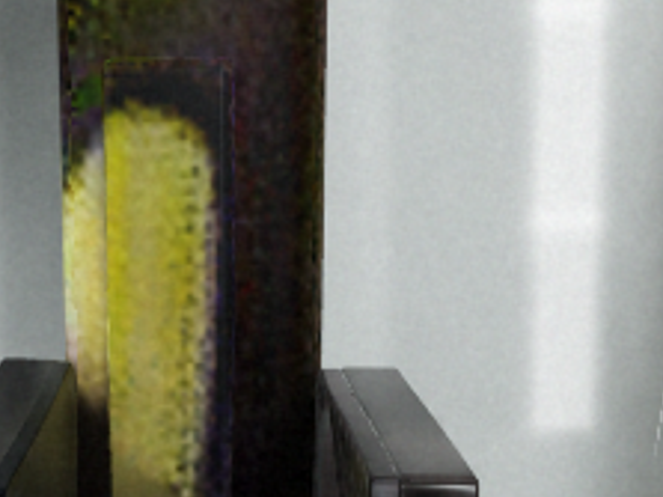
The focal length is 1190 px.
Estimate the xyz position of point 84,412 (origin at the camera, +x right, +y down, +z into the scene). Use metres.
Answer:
(-0.024, 0.016, 0.113)

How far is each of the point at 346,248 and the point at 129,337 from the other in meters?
0.060

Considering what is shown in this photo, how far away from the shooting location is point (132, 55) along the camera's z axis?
0.353ft

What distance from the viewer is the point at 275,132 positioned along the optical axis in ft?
0.362

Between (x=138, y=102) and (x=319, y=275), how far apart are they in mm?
24

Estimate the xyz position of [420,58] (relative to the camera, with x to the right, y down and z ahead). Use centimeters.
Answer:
(1.2, -2.5, 16.2)

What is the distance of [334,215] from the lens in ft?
0.538

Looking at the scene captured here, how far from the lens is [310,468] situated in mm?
118

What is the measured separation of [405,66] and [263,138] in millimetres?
56

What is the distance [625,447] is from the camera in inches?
6.88

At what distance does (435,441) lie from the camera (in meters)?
0.090

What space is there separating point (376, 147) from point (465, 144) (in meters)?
0.012

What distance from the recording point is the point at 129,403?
111 mm

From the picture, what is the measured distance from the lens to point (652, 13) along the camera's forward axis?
0.164 meters

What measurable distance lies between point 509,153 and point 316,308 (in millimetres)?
59

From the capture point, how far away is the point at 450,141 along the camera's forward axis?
6.46 inches

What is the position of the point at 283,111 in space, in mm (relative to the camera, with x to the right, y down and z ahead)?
(-4, -13, 110)
